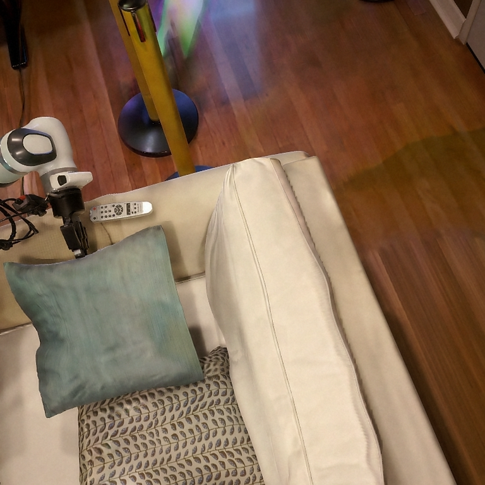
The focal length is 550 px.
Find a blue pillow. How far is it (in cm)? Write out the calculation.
Position in the image: (91, 326)
Opposite edges: (38, 337), (180, 302)
Apparent size = sqrt((180 - 38)**2 + (337 - 302)**2) = 146 px
Real size ~ 35.4 cm
Depth = focal length * real size / apparent size = 550 * 35.4 / 146 = 133.4 cm
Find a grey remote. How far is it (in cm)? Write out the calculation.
Position in the image: (112, 209)
Opposite edges: (89, 215), (152, 206)
Apparent size = sqrt((152 - 89)**2 + (215 - 206)**2) = 64 px
Real size ~ 17.0 cm
Depth = focal length * real size / apparent size = 550 * 17.0 / 64 = 146.1 cm
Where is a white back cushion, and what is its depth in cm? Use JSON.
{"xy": [299, 357], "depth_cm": 112.5}
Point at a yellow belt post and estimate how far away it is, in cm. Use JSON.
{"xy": [157, 74], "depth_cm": 150.8}
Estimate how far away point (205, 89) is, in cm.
249.6
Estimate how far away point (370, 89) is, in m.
2.42
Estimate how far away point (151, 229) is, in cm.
128.4
